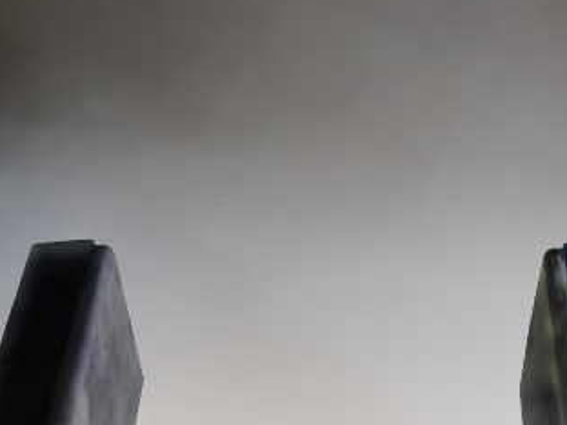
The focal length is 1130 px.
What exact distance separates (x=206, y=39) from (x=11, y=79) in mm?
54

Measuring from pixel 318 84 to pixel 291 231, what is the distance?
0.073 m

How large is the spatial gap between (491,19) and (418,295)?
0.443 feet

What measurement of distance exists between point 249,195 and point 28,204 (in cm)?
6.7

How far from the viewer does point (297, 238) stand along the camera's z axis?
1.066 ft

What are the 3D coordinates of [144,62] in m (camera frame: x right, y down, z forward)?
(-0.032, -0.034, 0.260)

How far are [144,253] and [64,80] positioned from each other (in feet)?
0.289

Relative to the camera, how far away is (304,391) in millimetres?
432

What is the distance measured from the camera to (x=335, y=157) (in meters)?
0.283

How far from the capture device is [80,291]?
0.095m

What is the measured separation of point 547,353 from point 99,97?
19.8 cm

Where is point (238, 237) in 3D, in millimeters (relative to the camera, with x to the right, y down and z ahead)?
(-13, 7, 329)

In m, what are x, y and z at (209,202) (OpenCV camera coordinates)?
(-0.020, -0.003, 0.313)

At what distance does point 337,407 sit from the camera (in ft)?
1.455

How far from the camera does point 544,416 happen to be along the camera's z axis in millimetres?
94

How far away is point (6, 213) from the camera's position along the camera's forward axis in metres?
0.337

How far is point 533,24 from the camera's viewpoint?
0.227 m

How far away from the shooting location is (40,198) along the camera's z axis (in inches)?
12.82
